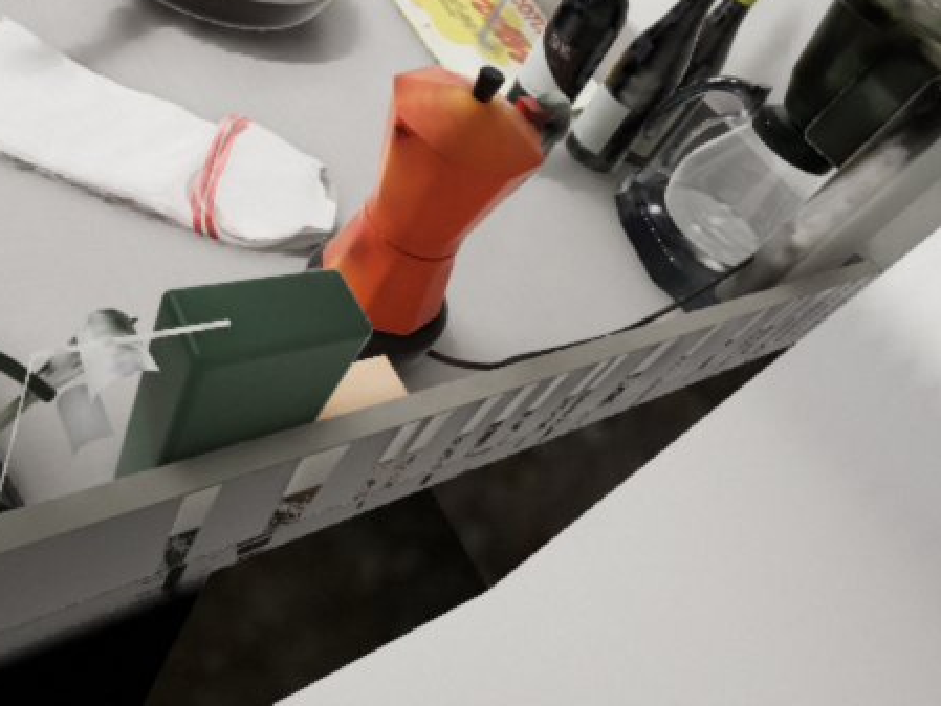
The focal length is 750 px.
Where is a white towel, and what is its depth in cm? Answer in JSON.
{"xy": [216, 197], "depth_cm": 64.6}
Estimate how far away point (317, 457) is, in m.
0.483
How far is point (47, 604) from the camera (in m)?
0.400
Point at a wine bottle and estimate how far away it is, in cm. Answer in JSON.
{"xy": [663, 55], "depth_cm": 85.4}
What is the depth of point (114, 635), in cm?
61.0
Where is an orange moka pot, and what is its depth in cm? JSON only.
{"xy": [439, 174], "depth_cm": 46.1}
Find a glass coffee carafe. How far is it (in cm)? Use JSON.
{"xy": [749, 160], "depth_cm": 79.3}
